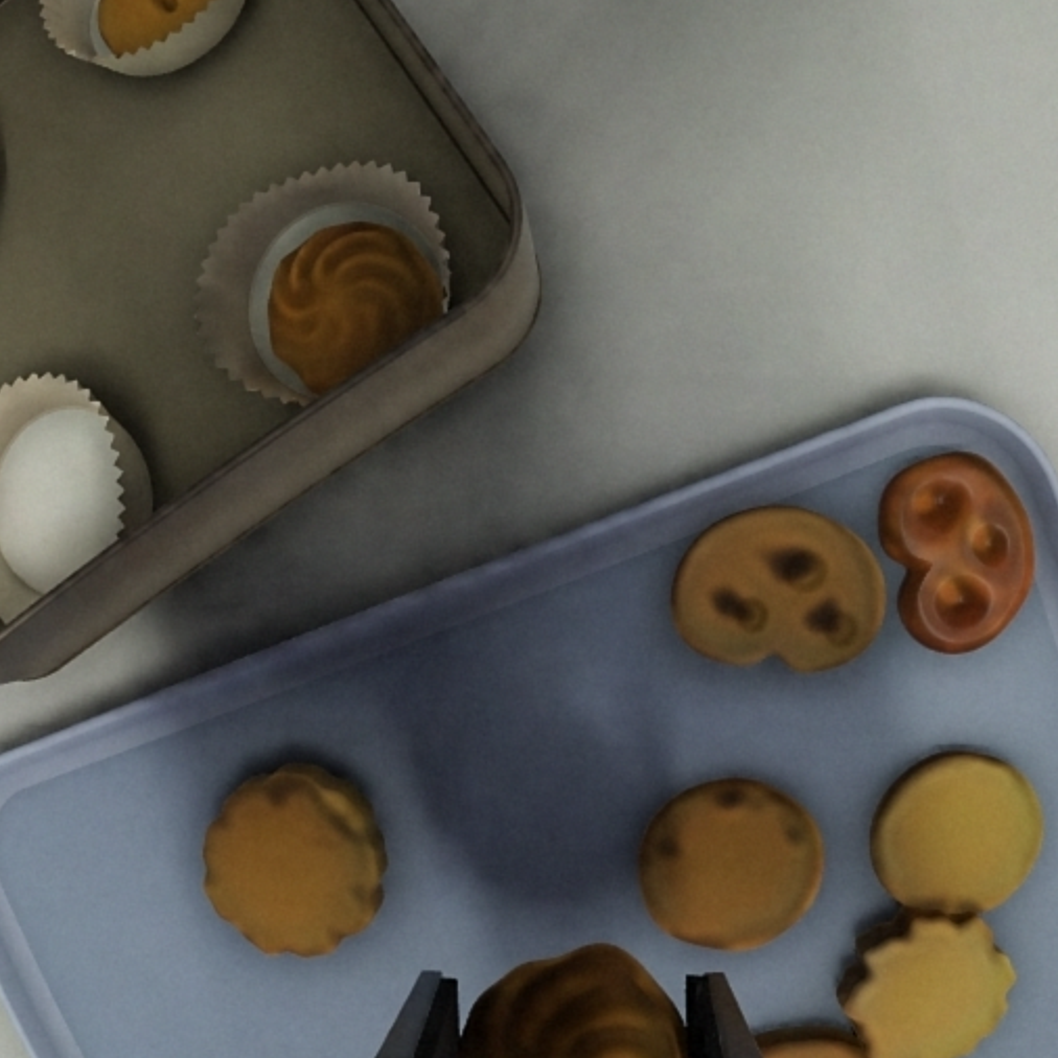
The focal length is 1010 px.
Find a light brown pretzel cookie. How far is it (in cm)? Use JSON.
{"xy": [760, 590], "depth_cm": 22.5}
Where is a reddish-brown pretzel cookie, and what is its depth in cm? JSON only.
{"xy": [967, 607], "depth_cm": 22.7}
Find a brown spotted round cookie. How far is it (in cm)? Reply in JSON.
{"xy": [705, 868], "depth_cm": 22.5}
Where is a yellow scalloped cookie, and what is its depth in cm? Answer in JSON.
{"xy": [950, 1002], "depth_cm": 21.9}
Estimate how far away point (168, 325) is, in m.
0.24
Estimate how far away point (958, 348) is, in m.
0.24
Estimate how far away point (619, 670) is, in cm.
23.4
